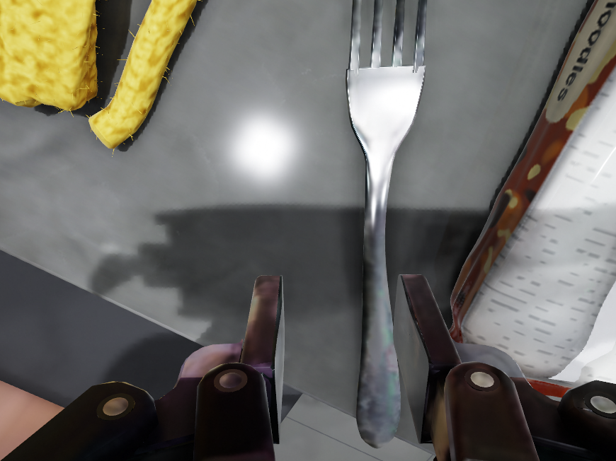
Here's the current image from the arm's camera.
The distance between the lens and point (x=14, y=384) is 15 inches.
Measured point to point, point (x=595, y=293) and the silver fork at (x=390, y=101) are 3 inches apart.
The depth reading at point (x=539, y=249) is 6 inches.
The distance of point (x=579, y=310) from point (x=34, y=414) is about 15 inches.
